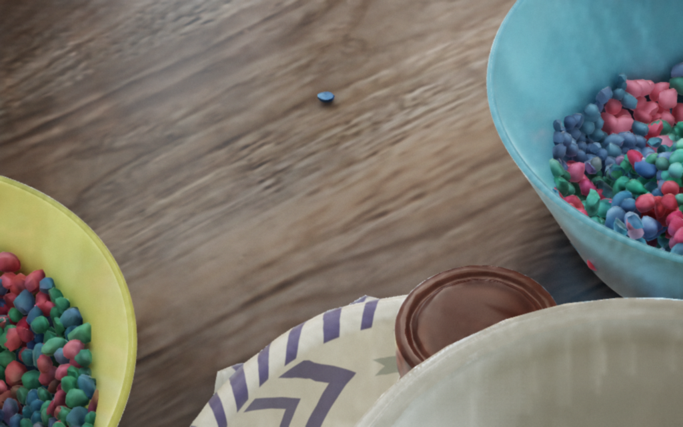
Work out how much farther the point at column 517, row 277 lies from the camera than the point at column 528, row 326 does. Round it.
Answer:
12 cm
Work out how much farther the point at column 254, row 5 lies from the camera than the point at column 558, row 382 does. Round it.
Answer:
37 cm
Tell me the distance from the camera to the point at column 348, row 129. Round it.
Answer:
70 cm
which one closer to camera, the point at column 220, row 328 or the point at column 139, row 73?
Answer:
The point at column 220, row 328
